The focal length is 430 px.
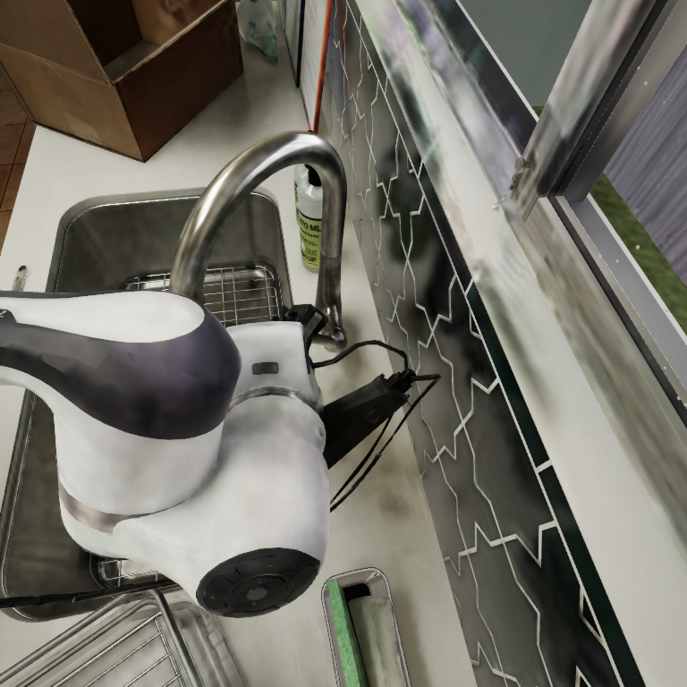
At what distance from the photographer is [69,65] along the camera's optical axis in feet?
2.552

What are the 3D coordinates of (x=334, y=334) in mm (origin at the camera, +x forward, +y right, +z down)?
(617, -13, -13)

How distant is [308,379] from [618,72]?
29.6 centimetres

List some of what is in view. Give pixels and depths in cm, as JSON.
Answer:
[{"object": "grey sponge", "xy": [380, 614], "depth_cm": 47.2}, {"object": "sink bottom grid", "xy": [275, 287], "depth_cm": 104.2}, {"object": "metal tap spout", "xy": [241, 182], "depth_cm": 35.1}, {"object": "green sponge", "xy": [343, 620], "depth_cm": 45.1}, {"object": "metal dish rack", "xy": [193, 669], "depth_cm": 38.6}]

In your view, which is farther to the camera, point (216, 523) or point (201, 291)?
point (201, 291)

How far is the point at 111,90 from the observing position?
79.0 cm

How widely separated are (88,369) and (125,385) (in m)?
0.019

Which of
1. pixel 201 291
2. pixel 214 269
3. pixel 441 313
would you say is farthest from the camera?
pixel 214 269

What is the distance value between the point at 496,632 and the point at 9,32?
1.169 m

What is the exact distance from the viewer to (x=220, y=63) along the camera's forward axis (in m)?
1.013

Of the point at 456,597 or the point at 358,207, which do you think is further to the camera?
the point at 358,207

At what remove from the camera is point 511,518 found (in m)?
0.351

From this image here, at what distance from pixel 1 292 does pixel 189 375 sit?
12.3 cm

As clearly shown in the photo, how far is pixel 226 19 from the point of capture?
0.975 m

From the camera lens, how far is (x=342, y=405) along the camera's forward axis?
0.414 metres

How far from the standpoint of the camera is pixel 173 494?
258mm

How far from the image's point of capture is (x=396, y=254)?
1.893 feet

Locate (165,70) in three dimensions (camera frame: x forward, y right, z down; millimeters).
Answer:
(868, -357, -546)
